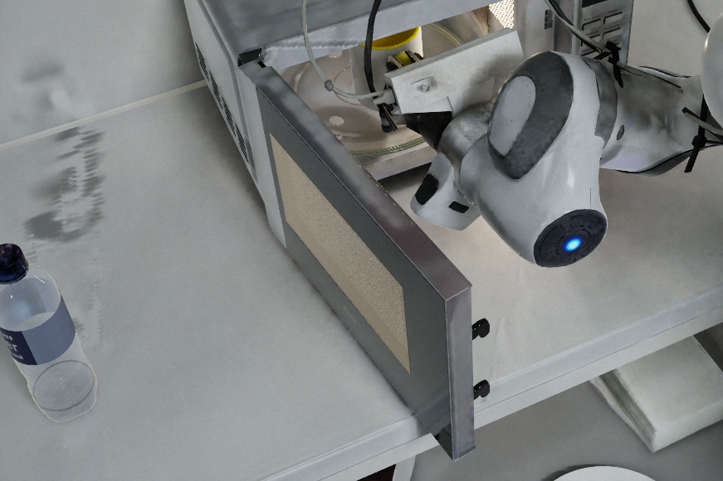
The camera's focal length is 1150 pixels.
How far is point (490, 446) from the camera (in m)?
1.306
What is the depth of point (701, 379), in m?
1.300
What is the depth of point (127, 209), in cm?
132.4
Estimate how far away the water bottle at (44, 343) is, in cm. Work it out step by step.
Actual size ≈ 5.9 cm
Edges: (13, 357), (75, 330)
Apparent size = √((75 − 13)² + (357 − 330)²) = 68 px
Depth = focal length × actual size ÷ apparent size = 1150 × 5.9 ÷ 68 = 99.8 cm
